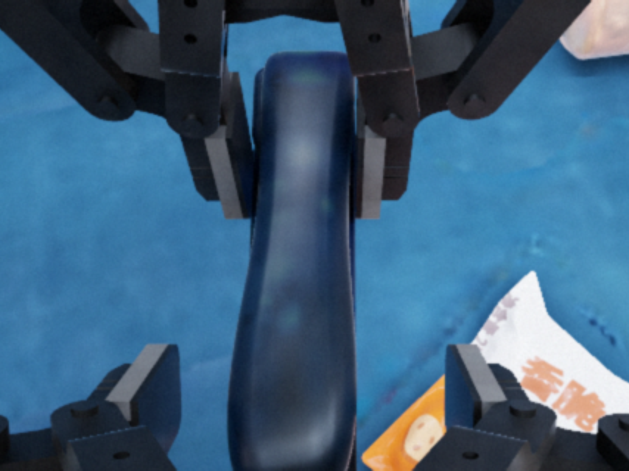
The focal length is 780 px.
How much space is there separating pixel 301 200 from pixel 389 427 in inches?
5.78

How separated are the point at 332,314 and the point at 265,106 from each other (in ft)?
0.203

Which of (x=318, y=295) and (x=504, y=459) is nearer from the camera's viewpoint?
(x=504, y=459)

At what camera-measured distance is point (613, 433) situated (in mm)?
133

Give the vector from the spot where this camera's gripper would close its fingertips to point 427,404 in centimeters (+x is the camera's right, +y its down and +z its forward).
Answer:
(4.4, 2.9, 11.0)

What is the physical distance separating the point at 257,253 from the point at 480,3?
0.247 feet

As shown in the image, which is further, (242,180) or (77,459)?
(242,180)

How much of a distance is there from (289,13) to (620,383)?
21.2cm

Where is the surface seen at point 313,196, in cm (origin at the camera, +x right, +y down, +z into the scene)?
(0.0, -0.9, 18.2)

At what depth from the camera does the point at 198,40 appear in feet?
0.499

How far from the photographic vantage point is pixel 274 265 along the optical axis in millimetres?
173

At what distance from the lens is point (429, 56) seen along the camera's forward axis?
0.577ft

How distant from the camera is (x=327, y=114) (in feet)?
0.642

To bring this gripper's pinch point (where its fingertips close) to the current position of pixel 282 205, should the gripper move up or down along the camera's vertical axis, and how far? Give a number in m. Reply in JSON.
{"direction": "up", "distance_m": 0.043}

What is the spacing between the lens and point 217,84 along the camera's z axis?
16.9 cm

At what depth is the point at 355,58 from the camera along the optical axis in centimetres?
15.5

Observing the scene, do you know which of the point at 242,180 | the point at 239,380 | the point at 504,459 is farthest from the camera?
the point at 242,180

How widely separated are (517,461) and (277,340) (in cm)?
6.2

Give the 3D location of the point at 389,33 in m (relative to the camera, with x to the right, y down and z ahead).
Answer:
(0.014, -0.039, 0.149)

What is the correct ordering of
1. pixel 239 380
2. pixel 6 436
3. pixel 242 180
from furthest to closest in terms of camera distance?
pixel 242 180 > pixel 239 380 > pixel 6 436

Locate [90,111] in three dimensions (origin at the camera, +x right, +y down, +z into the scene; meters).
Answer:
(-0.051, -0.028, 0.177)

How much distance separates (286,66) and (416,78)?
4.5 cm

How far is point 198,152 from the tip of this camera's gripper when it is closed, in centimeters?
6.4

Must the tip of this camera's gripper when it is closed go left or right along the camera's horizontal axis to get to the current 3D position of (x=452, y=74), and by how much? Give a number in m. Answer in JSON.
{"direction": "right", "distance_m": 0.031}

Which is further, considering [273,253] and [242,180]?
[242,180]

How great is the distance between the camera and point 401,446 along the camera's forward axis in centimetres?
29.0

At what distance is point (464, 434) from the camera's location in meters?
0.122
